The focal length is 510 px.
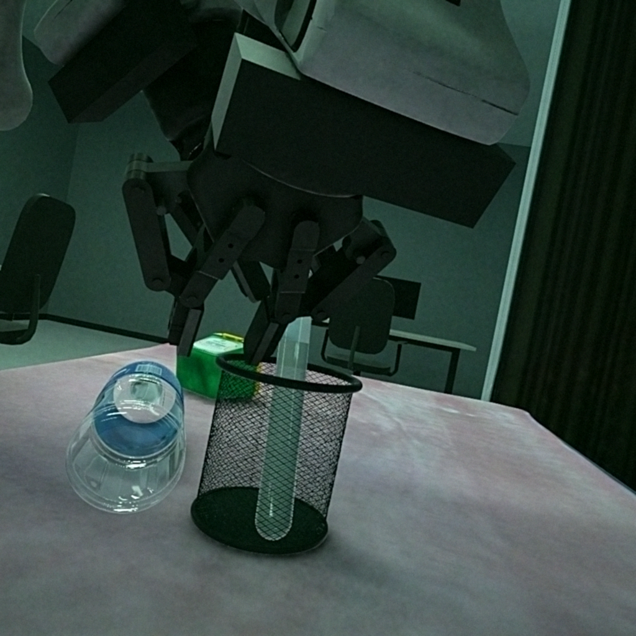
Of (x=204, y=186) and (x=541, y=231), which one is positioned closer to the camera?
(x=204, y=186)

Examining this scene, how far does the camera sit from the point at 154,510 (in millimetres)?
302

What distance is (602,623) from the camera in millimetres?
270

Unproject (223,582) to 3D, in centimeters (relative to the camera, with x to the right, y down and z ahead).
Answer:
(-4.5, 12.5, 24.2)

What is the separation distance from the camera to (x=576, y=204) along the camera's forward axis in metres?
1.09

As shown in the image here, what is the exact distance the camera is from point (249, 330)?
30.4 cm

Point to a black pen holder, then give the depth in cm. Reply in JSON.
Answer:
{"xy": [231, 512], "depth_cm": 31.1}

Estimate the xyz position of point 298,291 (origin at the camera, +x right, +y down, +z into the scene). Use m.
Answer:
(-0.010, -0.013, 0.259)

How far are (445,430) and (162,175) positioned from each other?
0.57 meters

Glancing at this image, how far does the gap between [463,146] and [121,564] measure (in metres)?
0.23

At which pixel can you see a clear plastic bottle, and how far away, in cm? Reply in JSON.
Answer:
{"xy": [133, 467], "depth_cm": 28.8}

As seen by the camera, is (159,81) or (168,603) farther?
(159,81)

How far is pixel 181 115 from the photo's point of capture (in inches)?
12.31

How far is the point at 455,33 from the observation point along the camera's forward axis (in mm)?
130

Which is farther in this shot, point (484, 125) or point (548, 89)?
point (548, 89)

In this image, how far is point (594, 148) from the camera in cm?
107.8

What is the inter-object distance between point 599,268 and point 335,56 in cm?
110.6

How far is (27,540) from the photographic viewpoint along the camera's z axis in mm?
246

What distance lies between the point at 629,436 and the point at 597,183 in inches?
20.57
